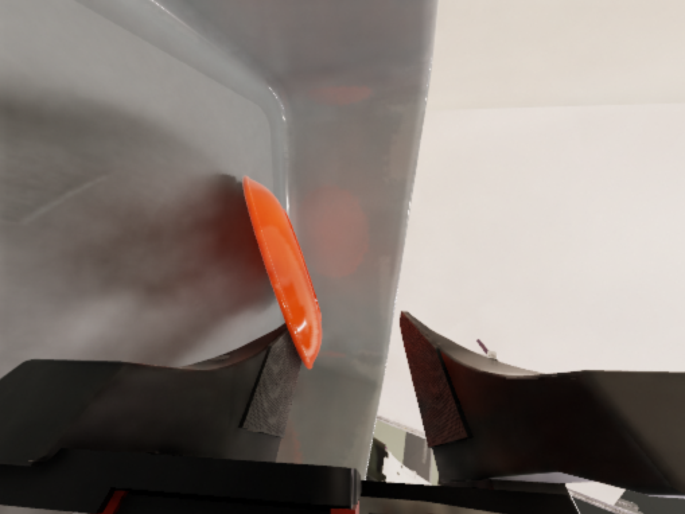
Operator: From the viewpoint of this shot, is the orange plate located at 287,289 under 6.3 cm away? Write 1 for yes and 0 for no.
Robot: 0
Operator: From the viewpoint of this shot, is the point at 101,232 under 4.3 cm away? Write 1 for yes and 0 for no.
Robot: 0
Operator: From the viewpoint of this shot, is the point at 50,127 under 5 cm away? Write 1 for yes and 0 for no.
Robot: 0
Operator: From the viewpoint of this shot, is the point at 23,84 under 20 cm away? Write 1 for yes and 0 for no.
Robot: 1
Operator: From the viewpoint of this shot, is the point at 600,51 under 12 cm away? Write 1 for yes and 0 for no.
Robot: 0
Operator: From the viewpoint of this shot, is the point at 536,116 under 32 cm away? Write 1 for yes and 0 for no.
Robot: 0
